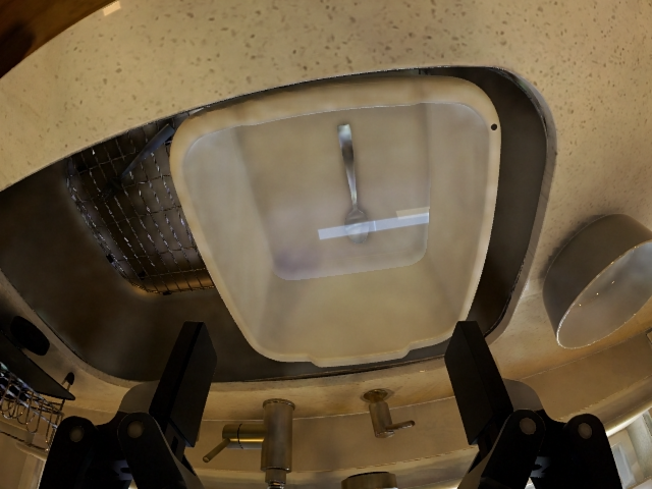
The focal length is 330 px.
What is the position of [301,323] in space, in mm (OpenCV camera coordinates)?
(-39, 122, 497)

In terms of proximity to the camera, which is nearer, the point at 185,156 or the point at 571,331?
the point at 185,156

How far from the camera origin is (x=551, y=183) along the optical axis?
0.829 feet

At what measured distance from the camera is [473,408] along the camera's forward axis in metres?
0.084

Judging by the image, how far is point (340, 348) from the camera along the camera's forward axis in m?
0.459

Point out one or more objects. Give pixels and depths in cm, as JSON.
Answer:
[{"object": "dish rack", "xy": [12, 362], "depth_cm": 34.8}, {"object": "plastic dish tub", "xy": [324, 216], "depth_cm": 48.1}, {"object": "fork", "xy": [149, 149], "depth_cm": 42.8}, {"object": "black oval disc", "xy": [25, 336], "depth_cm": 34.8}, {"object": "metal sink grid", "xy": [78, 170], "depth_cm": 44.4}, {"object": "grey bowl", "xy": [574, 285], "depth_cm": 25.8}]

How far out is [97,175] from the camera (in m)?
0.473

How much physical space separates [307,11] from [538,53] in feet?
0.562

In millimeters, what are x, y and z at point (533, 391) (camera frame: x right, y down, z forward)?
(62, 44, 78)

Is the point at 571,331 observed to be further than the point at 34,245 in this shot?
No

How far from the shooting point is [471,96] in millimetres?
236

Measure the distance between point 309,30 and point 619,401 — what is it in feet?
2.475

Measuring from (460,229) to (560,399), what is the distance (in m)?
0.403

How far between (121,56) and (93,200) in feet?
1.444

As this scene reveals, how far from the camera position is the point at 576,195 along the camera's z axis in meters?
0.259

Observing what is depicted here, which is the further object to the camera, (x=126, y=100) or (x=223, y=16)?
(x=126, y=100)

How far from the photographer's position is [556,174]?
245 mm

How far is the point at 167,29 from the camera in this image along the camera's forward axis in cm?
16.8
